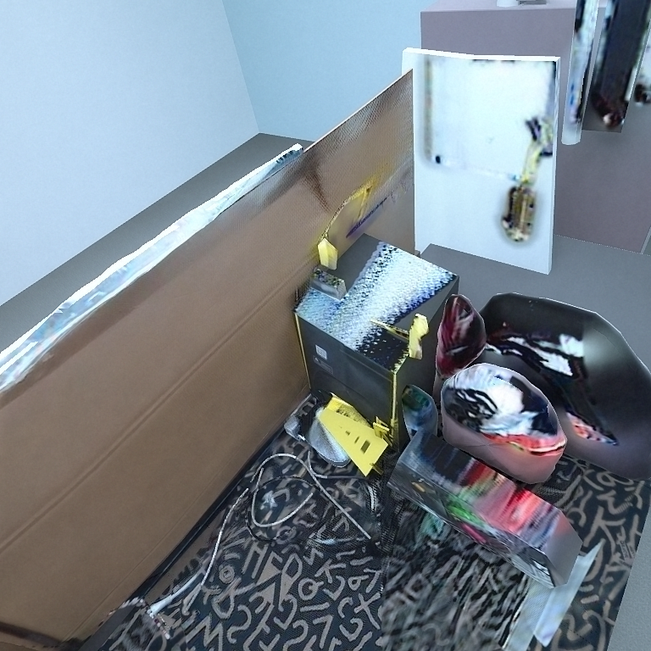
From where this photo was taken, how far away is the surface at <184, 641>? Use cm.
Answer: 64.8 cm
Along the viewing direction, how far away is the surface at <134, 624>? Use cm.
Answer: 67.5 cm
For this image, determine the depth of the surface at <470, 481>. Use cm.
Answer: 61.3 cm
